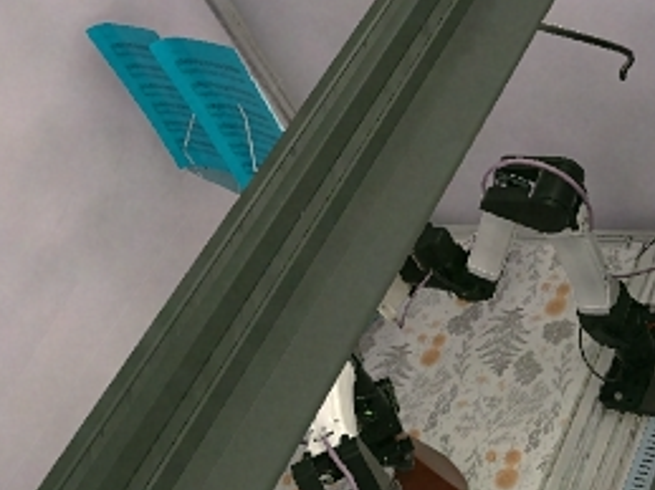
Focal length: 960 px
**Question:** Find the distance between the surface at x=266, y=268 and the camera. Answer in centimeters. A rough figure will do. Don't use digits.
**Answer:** fifty-three centimetres

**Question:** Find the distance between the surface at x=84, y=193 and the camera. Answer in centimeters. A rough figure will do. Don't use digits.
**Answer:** one hundred sixty-six centimetres

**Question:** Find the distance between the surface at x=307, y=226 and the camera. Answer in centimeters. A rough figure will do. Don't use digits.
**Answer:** fifty-four centimetres

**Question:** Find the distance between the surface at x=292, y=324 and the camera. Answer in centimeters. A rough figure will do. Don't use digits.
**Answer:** fifty-eight centimetres

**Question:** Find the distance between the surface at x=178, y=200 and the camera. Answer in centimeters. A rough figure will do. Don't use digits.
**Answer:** one hundred eighty-two centimetres

